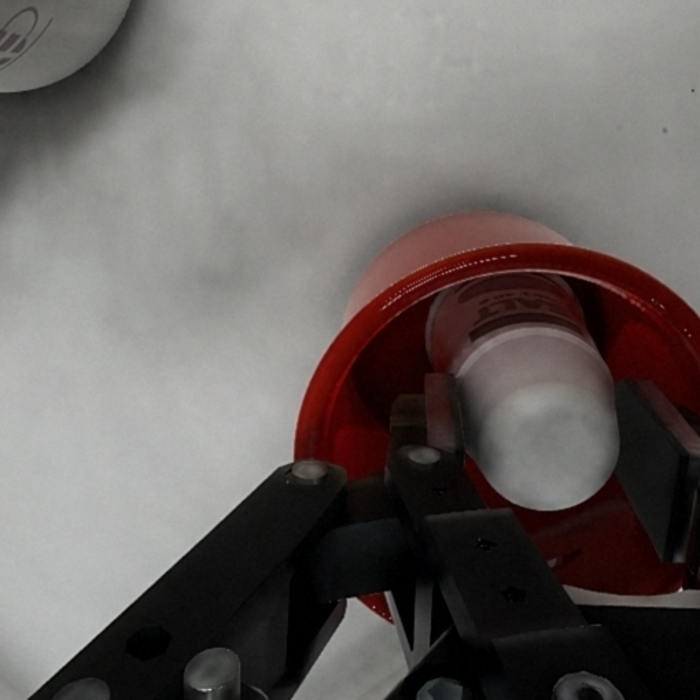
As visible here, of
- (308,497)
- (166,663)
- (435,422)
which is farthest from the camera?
(435,422)

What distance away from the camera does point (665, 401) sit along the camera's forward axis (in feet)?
0.485

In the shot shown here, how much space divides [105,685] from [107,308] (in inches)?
6.52

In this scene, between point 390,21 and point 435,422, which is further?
point 390,21

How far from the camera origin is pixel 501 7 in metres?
0.195

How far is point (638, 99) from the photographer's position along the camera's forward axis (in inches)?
7.91

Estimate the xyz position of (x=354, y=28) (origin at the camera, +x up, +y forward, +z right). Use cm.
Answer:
(8.9, 19.9, 0.1)

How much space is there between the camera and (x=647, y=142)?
0.205 metres

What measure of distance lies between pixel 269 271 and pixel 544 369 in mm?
103

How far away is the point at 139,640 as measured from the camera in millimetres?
88

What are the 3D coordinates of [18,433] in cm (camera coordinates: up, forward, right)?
(-2.6, 24.6, -10.5)

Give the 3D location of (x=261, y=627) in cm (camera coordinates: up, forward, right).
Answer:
(-3.5, 10.0, -1.1)

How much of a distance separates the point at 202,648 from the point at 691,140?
189 millimetres

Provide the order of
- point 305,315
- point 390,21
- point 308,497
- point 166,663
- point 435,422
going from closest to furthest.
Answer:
point 166,663
point 308,497
point 435,422
point 390,21
point 305,315

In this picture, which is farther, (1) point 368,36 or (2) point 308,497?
(1) point 368,36

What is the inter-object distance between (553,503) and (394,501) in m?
0.046

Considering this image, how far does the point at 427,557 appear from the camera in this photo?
9.9 centimetres

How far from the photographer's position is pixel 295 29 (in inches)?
7.87

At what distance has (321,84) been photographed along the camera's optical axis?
205 mm

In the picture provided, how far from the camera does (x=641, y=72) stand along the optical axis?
0.651ft

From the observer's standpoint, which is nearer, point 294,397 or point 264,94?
point 264,94

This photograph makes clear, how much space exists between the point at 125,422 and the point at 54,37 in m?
0.119

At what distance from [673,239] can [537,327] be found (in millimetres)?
82
